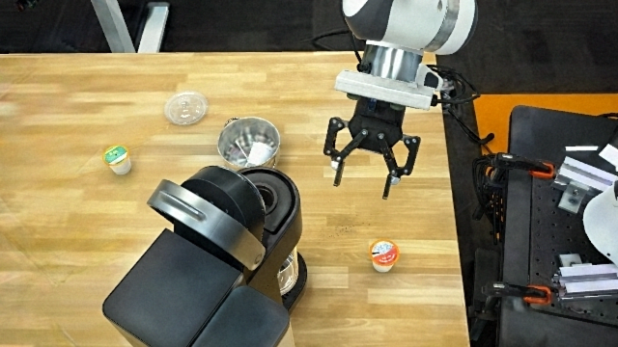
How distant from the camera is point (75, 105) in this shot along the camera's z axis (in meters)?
1.269

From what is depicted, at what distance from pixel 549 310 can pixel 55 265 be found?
85.8cm

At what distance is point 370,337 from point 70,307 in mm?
515

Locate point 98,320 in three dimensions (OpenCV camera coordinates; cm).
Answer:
(-35.7, 25.1, 99.8)

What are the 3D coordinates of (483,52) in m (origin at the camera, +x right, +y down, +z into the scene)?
(0.690, -0.480, 2.322)

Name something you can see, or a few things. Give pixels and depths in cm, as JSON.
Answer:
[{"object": "black coffee maker", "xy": [260, 230], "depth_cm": 70.8}, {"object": "coffee pod", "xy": [385, 258], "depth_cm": 99.3}, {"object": "clear lid", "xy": [193, 111], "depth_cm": 122.9}]

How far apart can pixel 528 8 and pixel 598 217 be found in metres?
1.746

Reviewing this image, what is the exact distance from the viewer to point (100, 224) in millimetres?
1102

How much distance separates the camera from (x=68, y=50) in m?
2.417

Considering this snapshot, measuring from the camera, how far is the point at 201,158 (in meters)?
1.178

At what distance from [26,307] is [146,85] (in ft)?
1.729

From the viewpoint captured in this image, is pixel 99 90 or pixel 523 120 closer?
pixel 523 120

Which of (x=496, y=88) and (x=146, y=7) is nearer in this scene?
(x=496, y=88)

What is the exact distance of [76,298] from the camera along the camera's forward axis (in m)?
1.021

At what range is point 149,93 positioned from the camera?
128.1 cm

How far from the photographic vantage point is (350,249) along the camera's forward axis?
3.458 feet

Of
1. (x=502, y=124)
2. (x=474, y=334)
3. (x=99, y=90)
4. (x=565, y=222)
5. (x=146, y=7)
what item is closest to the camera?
(x=565, y=222)

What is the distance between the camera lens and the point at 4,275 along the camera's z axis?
1.051 meters
